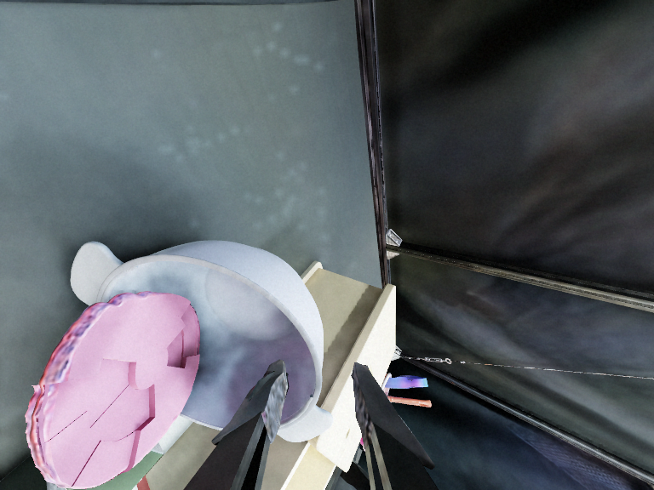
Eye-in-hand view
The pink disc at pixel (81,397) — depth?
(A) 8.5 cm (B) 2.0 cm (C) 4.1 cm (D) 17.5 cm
A
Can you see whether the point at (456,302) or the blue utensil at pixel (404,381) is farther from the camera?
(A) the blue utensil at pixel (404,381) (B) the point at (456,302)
B
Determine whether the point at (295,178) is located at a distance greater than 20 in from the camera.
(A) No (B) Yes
A
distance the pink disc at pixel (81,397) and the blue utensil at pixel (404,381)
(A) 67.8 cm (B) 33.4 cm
B
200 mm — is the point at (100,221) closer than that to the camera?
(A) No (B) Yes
B
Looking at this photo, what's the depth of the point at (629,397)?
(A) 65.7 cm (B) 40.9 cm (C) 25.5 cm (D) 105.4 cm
B
